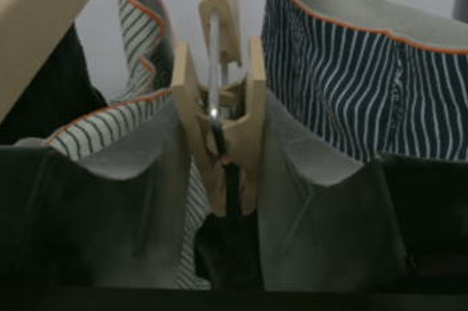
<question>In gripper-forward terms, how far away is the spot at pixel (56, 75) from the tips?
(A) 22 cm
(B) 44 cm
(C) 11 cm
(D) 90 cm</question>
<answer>C</answer>
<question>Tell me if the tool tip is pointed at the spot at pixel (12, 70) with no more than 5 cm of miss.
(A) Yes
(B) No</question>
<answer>B</answer>
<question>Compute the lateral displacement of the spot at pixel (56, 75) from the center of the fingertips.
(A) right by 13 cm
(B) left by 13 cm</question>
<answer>B</answer>
